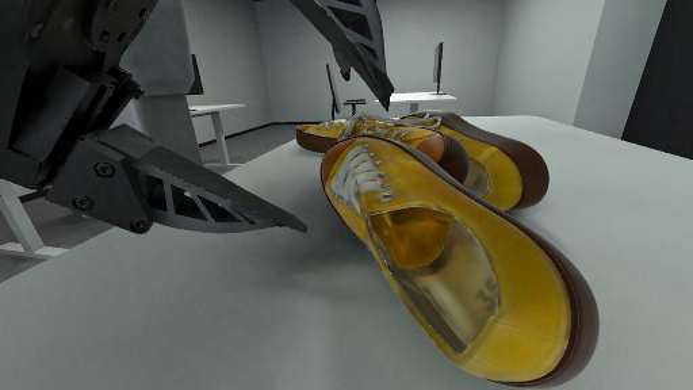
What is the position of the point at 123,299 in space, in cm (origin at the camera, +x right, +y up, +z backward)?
(-14.9, -7.0, -18.1)

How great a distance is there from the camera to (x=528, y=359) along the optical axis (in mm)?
80

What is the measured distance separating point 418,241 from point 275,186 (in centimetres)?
27.8

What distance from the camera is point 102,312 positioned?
0.172 m

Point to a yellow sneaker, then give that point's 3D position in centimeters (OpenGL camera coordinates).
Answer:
(424,215), at (4.1, -1.1, -14.2)

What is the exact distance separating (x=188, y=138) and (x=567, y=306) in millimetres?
497

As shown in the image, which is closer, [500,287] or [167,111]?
[500,287]

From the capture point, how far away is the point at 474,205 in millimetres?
120

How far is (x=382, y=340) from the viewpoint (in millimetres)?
143

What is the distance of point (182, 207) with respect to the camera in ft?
0.403

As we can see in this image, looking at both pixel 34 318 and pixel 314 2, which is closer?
pixel 314 2

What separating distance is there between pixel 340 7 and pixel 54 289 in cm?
26.6

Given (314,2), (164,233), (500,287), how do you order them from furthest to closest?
1. (164,233)
2. (314,2)
3. (500,287)

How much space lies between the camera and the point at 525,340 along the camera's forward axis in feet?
0.256

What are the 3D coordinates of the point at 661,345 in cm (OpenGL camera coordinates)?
(15.5, -7.4, -13.3)

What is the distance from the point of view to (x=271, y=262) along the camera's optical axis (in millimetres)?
213

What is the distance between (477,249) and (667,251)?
18.4 centimetres

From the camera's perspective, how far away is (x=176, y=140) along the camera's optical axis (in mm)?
416
